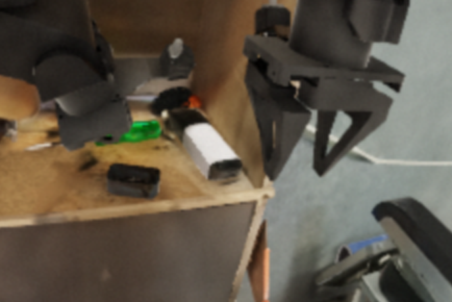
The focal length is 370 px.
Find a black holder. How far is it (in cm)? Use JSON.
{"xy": [147, 195], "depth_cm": 38.5}
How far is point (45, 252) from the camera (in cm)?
35.8
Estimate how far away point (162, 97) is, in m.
0.56
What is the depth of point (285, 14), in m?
0.30
